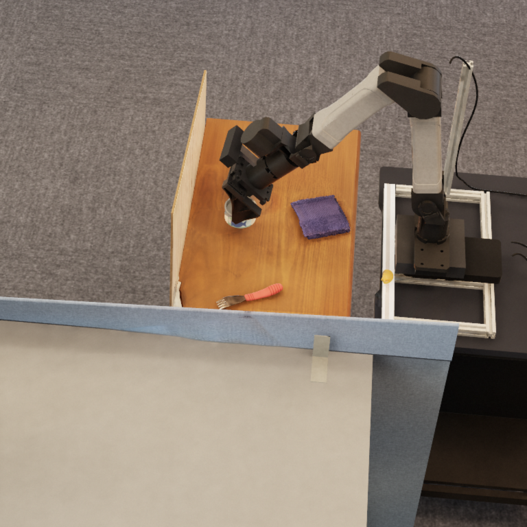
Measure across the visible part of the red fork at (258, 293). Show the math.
True span ≈ 13.7 cm
Opposite edges: (216, 304), (282, 287)
Apparent span = √((282 - 216)² + (304 - 287)²) = 68 px
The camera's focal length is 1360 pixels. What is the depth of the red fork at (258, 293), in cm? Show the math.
Distance from the camera = focal length × true span / apparent span = 1360 × 13.7 / 68 = 274.0 cm
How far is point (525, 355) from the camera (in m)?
2.687
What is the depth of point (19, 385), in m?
2.513
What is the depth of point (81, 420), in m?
2.463
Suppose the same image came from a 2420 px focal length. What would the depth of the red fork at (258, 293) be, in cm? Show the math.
Distance from the camera = focal length × true span / apparent span = 2420 × 13.7 / 68 = 487.6 cm
